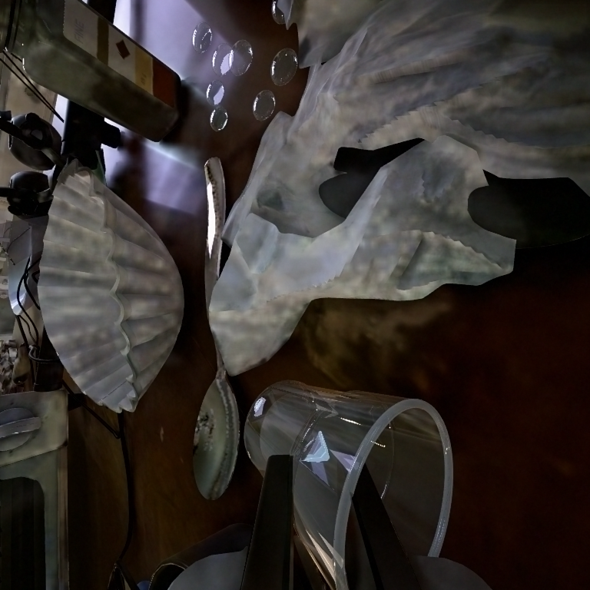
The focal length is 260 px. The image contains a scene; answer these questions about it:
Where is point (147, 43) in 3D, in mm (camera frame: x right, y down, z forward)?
(-145, -247, 255)

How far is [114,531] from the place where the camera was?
0.256 m

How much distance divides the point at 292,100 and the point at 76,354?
0.788ft

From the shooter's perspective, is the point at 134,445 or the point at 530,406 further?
the point at 134,445

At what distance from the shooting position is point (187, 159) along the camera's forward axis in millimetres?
205

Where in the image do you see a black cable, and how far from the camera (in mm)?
[129,485], 236 mm

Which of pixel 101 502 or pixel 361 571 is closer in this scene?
pixel 361 571

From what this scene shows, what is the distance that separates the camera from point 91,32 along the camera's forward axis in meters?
0.160

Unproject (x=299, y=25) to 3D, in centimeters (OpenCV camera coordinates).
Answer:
(0.2, -12.6, 12.1)

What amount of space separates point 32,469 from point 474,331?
40.6cm

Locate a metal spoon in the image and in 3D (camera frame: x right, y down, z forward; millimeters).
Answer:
(212, 481), at (-48, 108, 150)

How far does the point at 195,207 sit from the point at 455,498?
0.217 metres

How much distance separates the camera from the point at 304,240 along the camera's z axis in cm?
9.4

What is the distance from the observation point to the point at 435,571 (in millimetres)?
43

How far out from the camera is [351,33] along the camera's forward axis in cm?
11.0

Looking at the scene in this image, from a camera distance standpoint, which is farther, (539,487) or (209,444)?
(209,444)

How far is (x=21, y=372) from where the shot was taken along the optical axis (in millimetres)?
492

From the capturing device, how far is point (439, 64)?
71mm

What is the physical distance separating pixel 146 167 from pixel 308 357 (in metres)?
0.241

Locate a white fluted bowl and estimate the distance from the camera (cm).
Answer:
[88, 295], 21.8 cm
